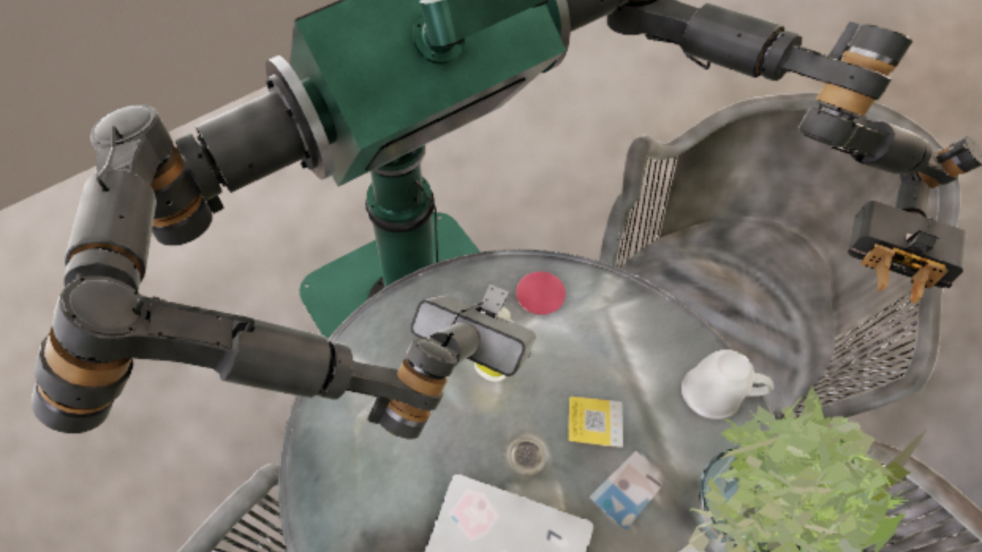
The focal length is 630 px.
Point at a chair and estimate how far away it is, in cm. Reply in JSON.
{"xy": [740, 225], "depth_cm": 152.9}
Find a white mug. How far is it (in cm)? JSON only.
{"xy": [721, 374], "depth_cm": 95.2}
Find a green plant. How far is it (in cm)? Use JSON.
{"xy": [751, 505], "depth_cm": 83.7}
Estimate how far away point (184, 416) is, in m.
1.867
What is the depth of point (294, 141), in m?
0.829
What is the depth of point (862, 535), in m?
0.770
